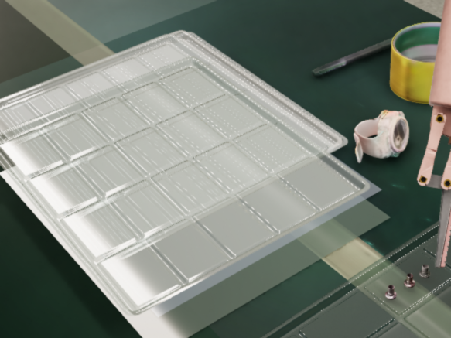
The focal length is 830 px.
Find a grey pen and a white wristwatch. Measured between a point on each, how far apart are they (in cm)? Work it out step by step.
Grey pen: at (355, 55), depth ≈ 96.2 cm
White wristwatch: at (397, 134), depth ≈ 81.4 cm
Offset in the image plane ≈ 11.2 cm
Depth offset = 96.2 - 81.4 = 14.8 cm
Total distance = √(offset in the image plane² + depth offset²) = √(11.2² + 14.8²) = 18.6 cm
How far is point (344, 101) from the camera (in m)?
0.906
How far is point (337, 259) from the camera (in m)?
0.723
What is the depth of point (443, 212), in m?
0.635
